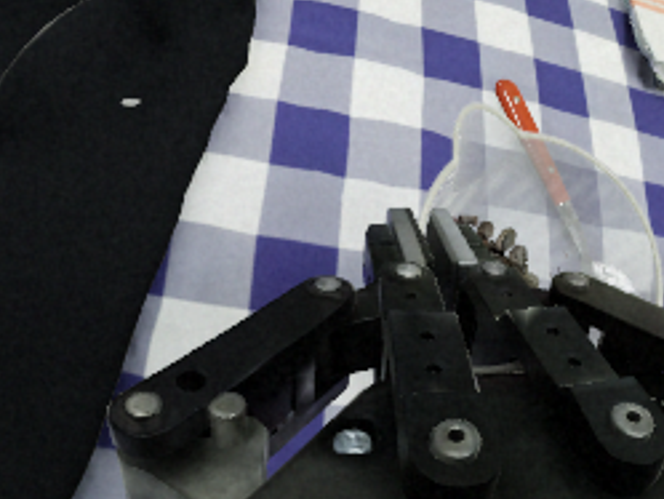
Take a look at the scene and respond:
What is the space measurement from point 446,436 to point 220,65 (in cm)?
27.6

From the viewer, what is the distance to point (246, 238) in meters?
0.297

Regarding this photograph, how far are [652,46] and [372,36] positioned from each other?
0.727 ft

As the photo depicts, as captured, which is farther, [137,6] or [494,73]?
[494,73]

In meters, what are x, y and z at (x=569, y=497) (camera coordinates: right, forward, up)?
(0.033, 0.072, -0.035)

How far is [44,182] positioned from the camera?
26.2 centimetres

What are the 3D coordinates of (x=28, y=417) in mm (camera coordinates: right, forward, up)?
(-135, 233, -81)

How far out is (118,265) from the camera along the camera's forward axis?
26.6 centimetres

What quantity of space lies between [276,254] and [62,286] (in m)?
0.108

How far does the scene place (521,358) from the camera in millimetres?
97

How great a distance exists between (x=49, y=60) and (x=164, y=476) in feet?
0.776

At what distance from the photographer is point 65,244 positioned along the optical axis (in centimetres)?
26.2

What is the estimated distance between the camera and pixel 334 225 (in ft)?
1.018

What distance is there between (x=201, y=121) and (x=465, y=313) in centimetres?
21.2

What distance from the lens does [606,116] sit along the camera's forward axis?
38.1 cm

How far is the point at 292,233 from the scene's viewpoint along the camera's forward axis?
0.303 m

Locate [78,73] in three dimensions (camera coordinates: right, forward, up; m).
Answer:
(-0.124, 0.256, 0.083)

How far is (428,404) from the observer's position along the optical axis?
3.06 inches

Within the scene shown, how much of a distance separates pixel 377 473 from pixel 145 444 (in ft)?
0.108
